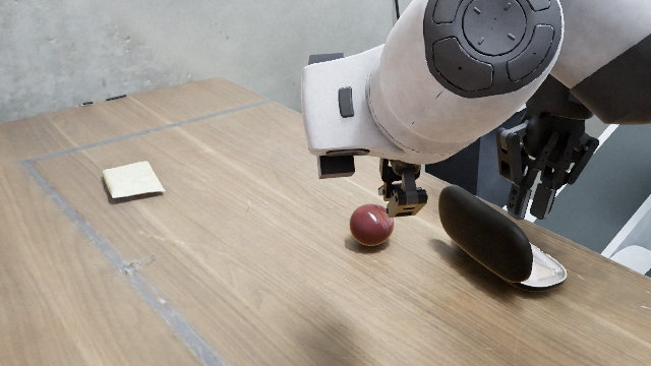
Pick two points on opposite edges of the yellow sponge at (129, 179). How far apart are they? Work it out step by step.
Real span ~ 7.3 cm
Endpoints: (105, 182), (156, 176)
Span in the image = sqrt((156 - 105)**2 + (182 - 176)**2) = 51 px
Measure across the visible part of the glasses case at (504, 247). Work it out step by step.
Real span ~ 17.2 cm
Endpoints: (438, 198), (557, 287)
Span in the image = sqrt((557 - 438)**2 + (287 - 198)**2) = 149 px
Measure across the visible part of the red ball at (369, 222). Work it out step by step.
Real span ~ 5.3 cm
Endpoints: (357, 207), (384, 241)
Span in the image = sqrt((384 - 357)**2 + (241 - 207)**2) = 43 px
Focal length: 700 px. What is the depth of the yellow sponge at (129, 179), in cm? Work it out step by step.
Depth = focal length * real span / span in the image = 700 * 7.3 / 51 = 100.2 cm
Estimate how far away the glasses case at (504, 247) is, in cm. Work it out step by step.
Depth = focal length * real span / span in the image = 700 * 17.2 / 149 = 80.8 cm
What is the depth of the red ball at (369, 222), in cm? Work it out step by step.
Depth = focal length * real span / span in the image = 700 * 5.3 / 43 = 86.3 cm
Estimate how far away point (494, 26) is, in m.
0.347
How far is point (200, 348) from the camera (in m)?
0.705
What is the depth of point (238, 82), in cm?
160.0
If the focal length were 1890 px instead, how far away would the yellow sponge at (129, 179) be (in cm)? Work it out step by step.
Depth = focal length * real span / span in the image = 1890 * 7.3 / 51 = 270.5 cm
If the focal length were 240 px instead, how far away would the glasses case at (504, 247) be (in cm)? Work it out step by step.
Depth = focal length * real span / span in the image = 240 * 17.2 / 149 = 27.7 cm
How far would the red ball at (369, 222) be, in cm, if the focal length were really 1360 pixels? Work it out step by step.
Depth = focal length * real span / span in the image = 1360 * 5.3 / 43 = 167.6 cm
